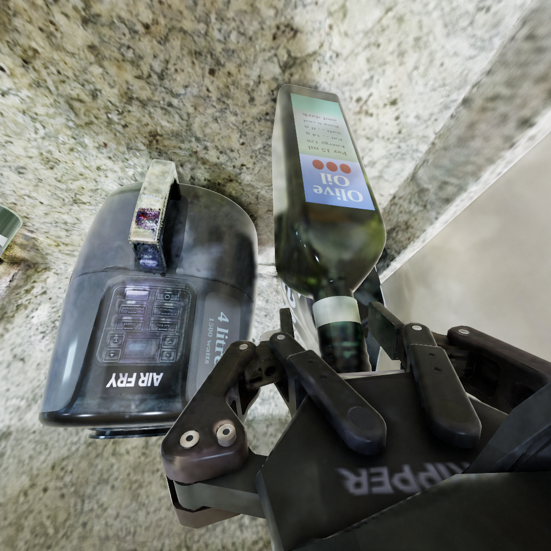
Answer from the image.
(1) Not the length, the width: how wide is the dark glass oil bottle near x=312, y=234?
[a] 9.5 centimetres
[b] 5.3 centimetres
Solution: [a]
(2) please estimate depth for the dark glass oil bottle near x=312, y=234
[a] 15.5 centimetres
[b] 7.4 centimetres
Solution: [a]
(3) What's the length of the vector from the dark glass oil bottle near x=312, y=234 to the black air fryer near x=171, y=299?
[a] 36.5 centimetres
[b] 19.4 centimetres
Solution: [b]
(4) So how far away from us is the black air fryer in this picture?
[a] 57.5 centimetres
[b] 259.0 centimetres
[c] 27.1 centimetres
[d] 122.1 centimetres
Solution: [c]
